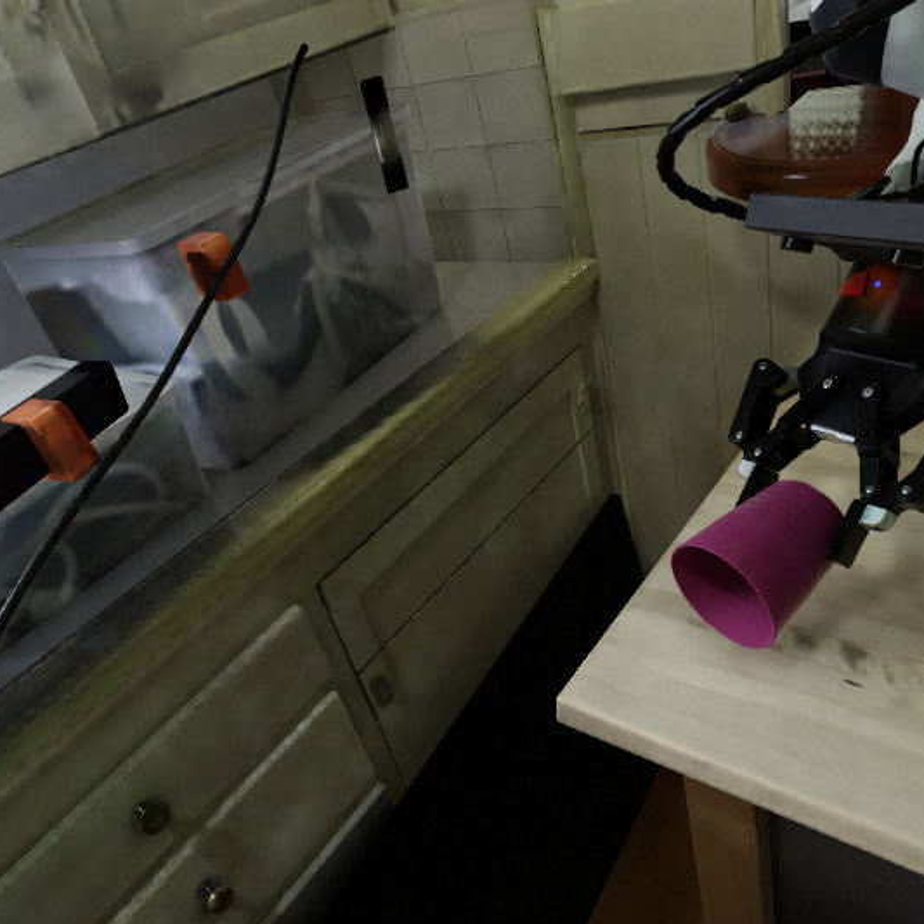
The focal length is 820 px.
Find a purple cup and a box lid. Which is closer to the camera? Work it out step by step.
Purple cup: at (763, 564), depth ≈ 44.8 cm
Box lid: at (234, 169), depth ≈ 92.4 cm
Compare the depths: 44.8 < 92.4
Closer: purple cup
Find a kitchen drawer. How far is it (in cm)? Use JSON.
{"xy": [104, 831], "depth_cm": 70.7}
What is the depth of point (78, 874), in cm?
69.5
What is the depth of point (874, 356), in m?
0.478
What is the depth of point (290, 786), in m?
0.880
